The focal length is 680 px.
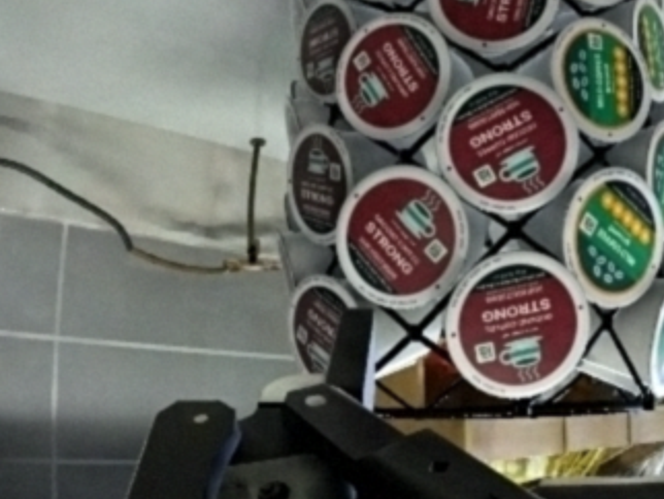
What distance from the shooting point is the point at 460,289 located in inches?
8.67

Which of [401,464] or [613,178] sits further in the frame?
[613,178]

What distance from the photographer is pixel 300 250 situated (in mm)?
289

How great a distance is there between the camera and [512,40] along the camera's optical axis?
0.793 ft

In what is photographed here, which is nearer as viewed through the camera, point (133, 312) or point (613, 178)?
point (613, 178)

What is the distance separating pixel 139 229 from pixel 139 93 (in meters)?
0.124

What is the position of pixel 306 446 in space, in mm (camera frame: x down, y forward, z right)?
(31, 104, -4)

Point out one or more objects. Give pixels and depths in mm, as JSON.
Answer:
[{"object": "coffee pod", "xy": [526, 297], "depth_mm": 218}]

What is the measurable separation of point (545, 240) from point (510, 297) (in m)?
0.034

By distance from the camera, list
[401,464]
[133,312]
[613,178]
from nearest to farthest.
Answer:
[401,464] < [613,178] < [133,312]

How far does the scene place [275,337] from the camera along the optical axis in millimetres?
694

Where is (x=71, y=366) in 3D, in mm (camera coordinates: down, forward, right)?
(97, 559, -229)

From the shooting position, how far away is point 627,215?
0.229 meters

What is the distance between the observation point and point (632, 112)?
24.5 cm

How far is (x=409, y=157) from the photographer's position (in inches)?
9.85

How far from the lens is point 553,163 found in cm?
22.8

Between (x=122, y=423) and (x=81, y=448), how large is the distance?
45mm

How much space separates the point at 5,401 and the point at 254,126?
33.5cm
